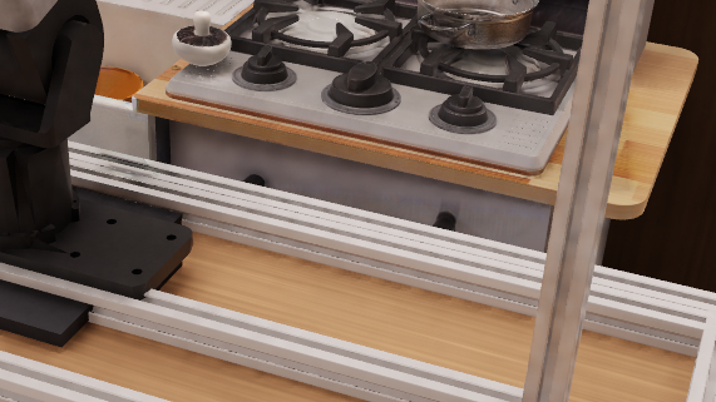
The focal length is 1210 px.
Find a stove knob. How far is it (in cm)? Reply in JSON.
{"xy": [475, 113], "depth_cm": 86.3}
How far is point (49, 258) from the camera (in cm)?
68.1
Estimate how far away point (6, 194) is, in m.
0.672
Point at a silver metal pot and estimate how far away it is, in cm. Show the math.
Location: (488, 14)
Opposite edges: (417, 11), (532, 11)
Span in pixels = 532 − 417 = 115 px
True span ≈ 8.9 cm
Depth = focal length × true span ÷ span in pixels = 1210 × 8.9 ÷ 115 = 93.6 cm
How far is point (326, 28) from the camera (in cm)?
99.2
